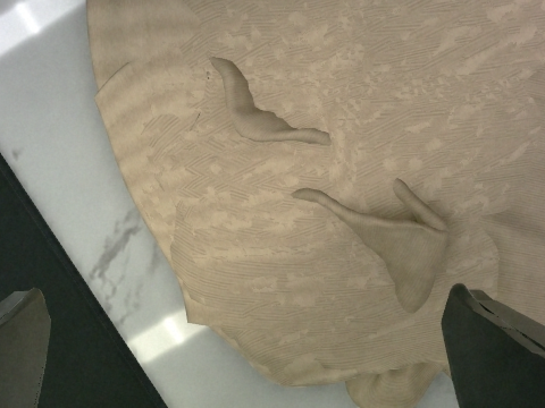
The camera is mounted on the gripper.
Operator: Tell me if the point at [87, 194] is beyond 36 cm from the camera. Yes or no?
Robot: No
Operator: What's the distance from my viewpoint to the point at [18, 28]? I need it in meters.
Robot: Depth: 0.277 m.
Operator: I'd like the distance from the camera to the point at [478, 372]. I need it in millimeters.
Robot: Its depth is about 132 mm.
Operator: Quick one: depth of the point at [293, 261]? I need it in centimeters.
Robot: 28.5 cm, roughly.
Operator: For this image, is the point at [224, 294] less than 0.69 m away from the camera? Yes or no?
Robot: Yes
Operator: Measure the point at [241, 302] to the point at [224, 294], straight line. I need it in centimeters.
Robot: Approximately 0.7 cm.
